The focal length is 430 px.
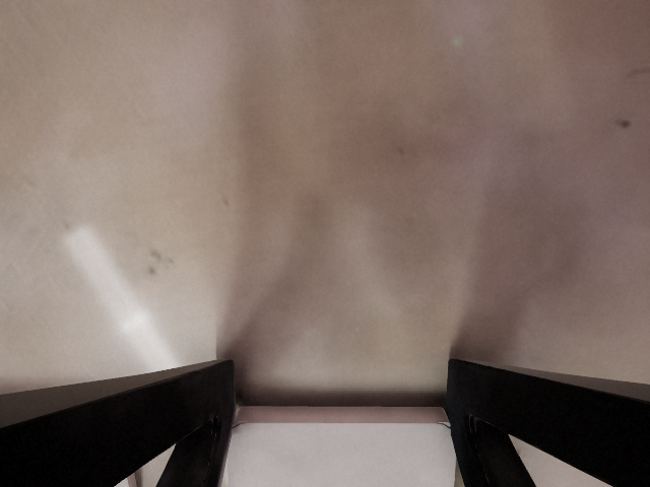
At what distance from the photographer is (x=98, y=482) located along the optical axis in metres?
0.04

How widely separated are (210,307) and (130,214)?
2.7 centimetres

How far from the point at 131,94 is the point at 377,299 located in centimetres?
6.9

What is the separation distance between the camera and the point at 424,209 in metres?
0.09

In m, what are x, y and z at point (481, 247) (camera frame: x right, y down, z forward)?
(0.035, 0.001, 0.095)

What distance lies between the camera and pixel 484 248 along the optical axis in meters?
0.10

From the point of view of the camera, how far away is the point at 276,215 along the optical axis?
0.09 metres

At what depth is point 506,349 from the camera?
10.0cm

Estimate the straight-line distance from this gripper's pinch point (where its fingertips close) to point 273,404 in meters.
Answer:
0.02

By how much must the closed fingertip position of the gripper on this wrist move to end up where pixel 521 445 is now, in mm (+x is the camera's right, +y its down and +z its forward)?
(44, 16, 6)

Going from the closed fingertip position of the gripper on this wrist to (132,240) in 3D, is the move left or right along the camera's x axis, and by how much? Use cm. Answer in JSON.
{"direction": "left", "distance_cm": 4.7}

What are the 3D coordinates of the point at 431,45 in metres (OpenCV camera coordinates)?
(0.021, -0.040, 0.087)

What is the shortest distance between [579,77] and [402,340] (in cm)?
6.7

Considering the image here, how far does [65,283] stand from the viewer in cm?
9.8

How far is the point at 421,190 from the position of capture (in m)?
0.09

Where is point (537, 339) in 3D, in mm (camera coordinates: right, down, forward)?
(49, 22, 99)

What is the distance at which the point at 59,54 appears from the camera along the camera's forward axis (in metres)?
0.09

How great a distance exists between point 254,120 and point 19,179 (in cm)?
5.3

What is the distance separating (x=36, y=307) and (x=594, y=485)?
14.2 centimetres

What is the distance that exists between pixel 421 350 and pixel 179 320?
57mm

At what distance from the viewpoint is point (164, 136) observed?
91 millimetres

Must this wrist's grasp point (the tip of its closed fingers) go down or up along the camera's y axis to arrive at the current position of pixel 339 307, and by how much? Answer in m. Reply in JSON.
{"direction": "up", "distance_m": 0.019}
